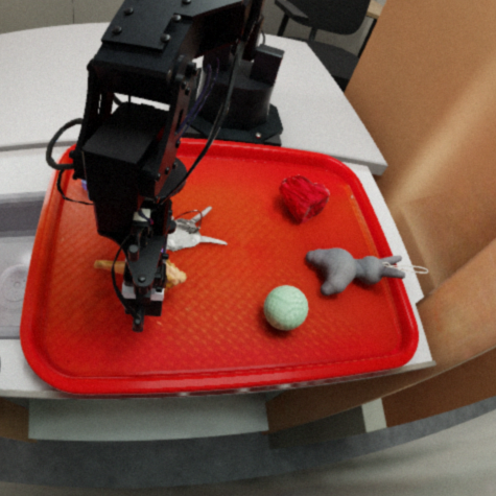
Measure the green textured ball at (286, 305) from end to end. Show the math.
Physical size ≈ 4.0 cm
Endpoints: (286, 285), (286, 329)
Size in the image = 329 - 285 = 44 px
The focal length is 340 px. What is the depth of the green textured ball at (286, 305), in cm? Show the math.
Distance = focal length * physical size / size in the image = 340 * 4.0 / 44 = 30.9 cm
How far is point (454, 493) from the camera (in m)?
0.230
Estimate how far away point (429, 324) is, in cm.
35.4
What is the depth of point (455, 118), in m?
0.338
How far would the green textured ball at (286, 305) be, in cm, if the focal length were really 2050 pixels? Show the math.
Distance = focal length * physical size / size in the image = 2050 * 4.0 / 44 = 186.4 cm
